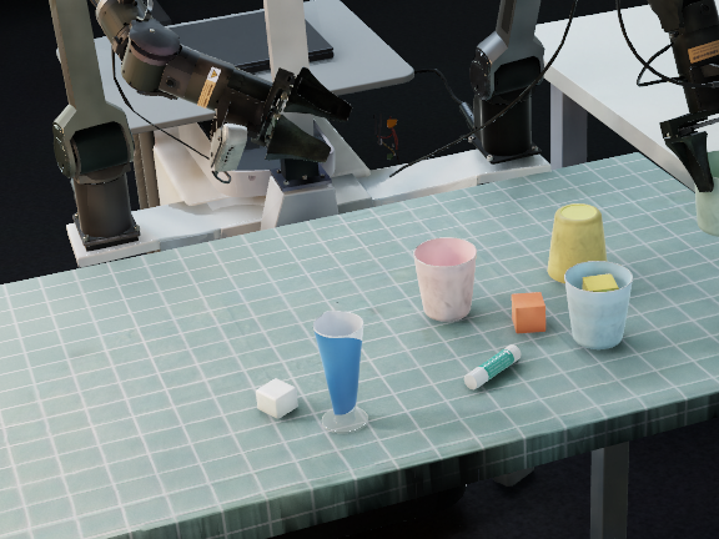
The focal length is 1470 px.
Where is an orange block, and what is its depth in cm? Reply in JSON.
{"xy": [528, 322], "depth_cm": 173.0}
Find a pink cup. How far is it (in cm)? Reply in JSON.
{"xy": [445, 272], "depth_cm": 172.9}
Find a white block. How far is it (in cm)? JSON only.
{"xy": [282, 398], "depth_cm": 161.2}
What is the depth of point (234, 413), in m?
1.639
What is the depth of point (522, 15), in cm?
200.1
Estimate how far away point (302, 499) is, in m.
1.504
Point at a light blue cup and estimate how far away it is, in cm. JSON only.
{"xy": [601, 331], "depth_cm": 167.0}
